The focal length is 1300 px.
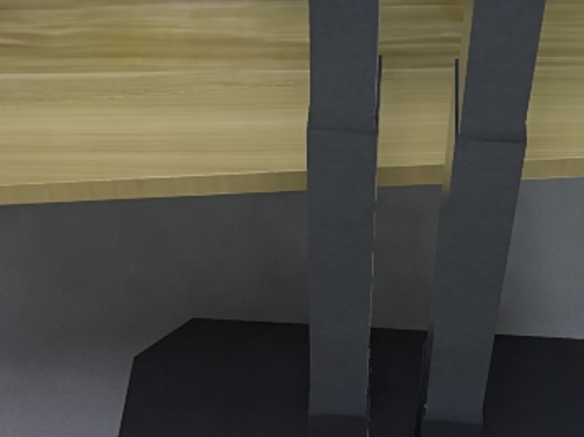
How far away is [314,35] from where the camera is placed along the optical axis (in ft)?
2.512

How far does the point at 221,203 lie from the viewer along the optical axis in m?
2.011

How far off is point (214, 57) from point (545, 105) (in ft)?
0.947

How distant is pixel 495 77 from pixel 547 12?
16.49 inches

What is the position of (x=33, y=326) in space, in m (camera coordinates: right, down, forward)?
(-0.367, 0.154, 1.867)

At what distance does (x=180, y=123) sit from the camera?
1088 millimetres

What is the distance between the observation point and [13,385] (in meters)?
1.804

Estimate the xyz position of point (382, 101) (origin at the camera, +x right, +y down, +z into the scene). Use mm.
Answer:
(77, -99, 1100)

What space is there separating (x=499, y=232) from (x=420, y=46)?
30.7cm

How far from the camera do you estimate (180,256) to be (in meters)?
1.944

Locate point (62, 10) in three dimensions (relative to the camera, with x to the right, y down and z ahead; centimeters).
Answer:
(-20.7, -18.8, 118.2)

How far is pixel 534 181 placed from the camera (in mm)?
2026

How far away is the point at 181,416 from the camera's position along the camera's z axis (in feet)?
4.879

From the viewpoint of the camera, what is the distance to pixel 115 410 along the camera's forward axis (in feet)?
5.823

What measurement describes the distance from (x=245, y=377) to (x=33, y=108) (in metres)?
0.527

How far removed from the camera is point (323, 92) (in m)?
0.800
